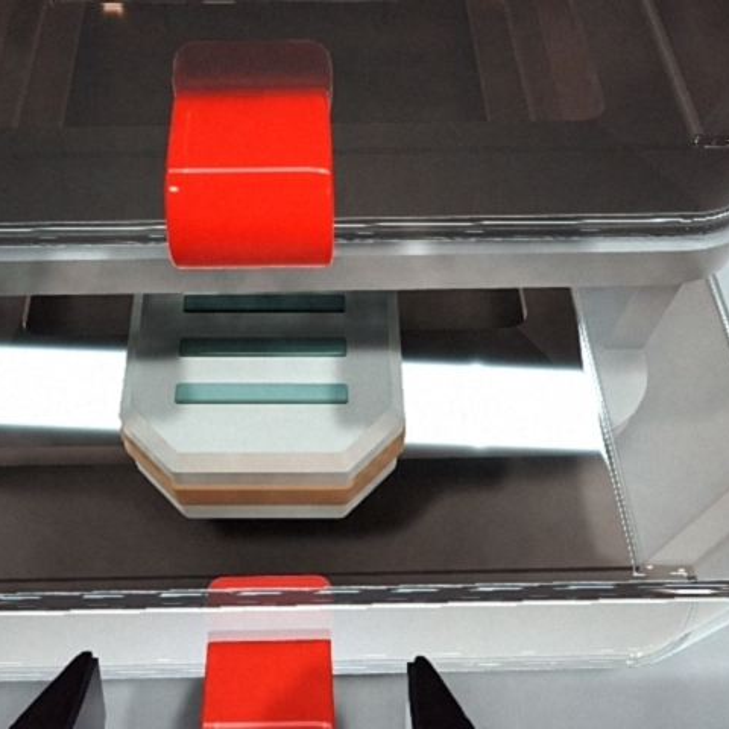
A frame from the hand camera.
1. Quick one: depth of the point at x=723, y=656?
Relative to the camera, the point at x=723, y=656 sits at a depth of 14 centimeters.
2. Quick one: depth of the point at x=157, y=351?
Relative to the camera, the point at x=157, y=351 sits at a depth of 13 centimeters.
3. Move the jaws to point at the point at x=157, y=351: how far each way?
Aligning the claw with the point at x=157, y=351 in the end effector's frame takes 2 centimeters left and 3 centimeters up.
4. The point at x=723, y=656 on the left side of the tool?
No
